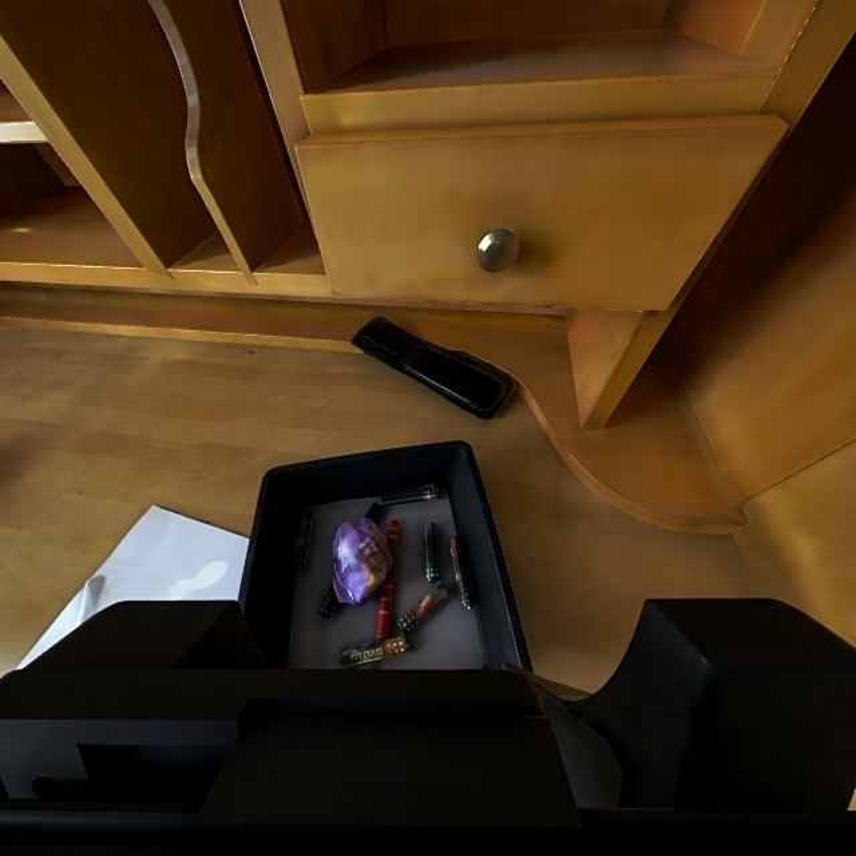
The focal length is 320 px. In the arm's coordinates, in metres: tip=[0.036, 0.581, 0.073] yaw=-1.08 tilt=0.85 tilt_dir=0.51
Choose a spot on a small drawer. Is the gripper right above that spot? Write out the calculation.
Small drawer: pixel (399, 232)
Where the gripper would land: (445, 667)
Error right in the image ≈ -0.016 m
Error up in the image ≈ 0.195 m
Image right, in the arm's axes = (cos(yaw), sin(yaw)) = (cos(-1.08), sin(-1.08)) = (0.471, -0.882)
Image up, in the arm's axes = (-sin(yaw), cos(yaw)) = (0.882, 0.471)
Move = error right × image right + error up × image up = -0.016 × (0.471, -0.882) + 0.195 × (0.882, 0.471) = (0.164, 0.106) m
Goal = tip + move = (0.036, 0.581) + (0.164, 0.106) = (0.200, 0.687) m
Distance to move = √(0.164² + 0.106²) = 0.195 m
Lined up (within 0.02 m)? 0.195 ≥ 0.02, so no
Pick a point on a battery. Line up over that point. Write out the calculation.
Battery: pixel (388, 498)
Where the gripper would land: (445, 667)
Error right in the image ≈ -0.045 m
Error up in the image ≈ 0.117 m
Image right, in the arm's axes = (cos(yaw), sin(yaw)) = (cos(-1.08), sin(-1.08)) = (0.471, -0.882)
Image up, in the arm's axes = (-sin(yaw), cos(yaw)) = (0.882, 0.471)
Move = error right × image right + error up × image up = -0.045 × (0.471, -0.882) + 0.117 × (0.882, 0.471) = (0.082, 0.095) m
Goal = tip + move = (0.036, 0.581) + (0.082, 0.095) = (0.118, 0.676) m
Distance to move = √(0.082² + 0.095²) = 0.125 m
Lined up to begin with (within 0.02 m)? 0.125 ≥ 0.02, so no
